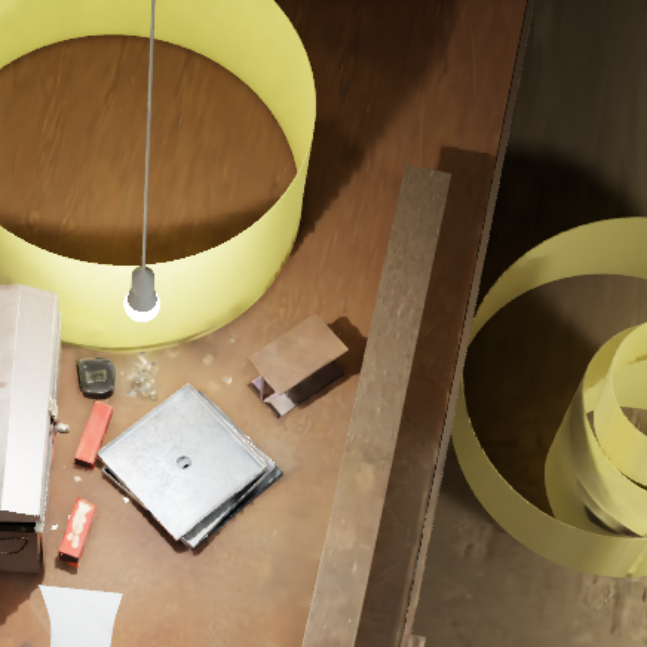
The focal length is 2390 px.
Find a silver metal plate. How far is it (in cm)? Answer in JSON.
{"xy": [187, 506], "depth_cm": 449.0}
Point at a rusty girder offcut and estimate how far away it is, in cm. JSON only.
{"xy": [297, 362], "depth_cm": 454.2}
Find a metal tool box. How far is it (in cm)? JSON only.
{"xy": [6, 483], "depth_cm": 421.2}
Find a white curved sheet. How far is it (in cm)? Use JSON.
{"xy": [77, 623], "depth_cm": 423.4}
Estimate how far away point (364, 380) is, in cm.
454.1
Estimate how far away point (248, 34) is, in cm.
474.4
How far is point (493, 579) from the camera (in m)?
5.268
